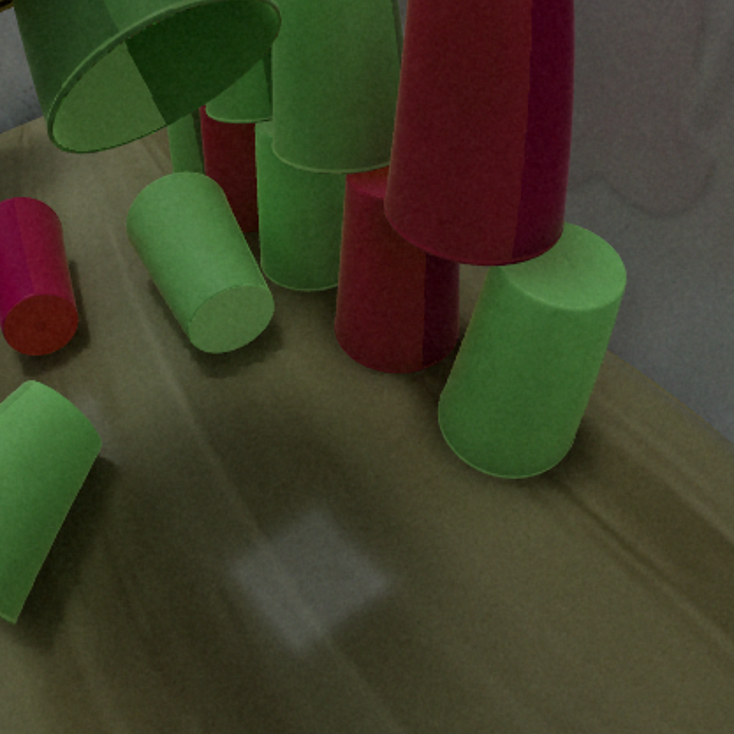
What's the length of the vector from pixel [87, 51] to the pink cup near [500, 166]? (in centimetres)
9.6 centimeters.

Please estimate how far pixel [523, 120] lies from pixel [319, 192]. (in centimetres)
12.6 centimeters.

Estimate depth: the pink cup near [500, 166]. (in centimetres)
10.8 centimeters.

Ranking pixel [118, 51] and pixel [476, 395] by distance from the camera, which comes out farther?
Pixel [476, 395].

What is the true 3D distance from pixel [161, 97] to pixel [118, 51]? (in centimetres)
2.0 centimeters.

